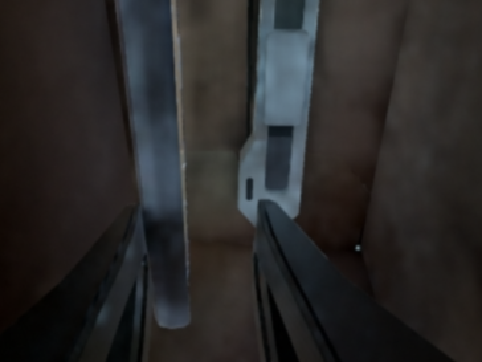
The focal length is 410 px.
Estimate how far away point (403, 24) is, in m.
0.139
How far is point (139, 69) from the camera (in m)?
0.078
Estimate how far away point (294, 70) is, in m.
0.136
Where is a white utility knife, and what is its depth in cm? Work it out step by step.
Pixel: (284, 118)
Edge pixels: (258, 47), (313, 52)
Span in the image = √((313 − 258)² + (52 − 47)²) = 55 px
Actual span ≈ 1.8 cm
Distance from the camera = focal length × actual span ÷ span in the image = 410 × 1.8 ÷ 55 = 13.4 cm
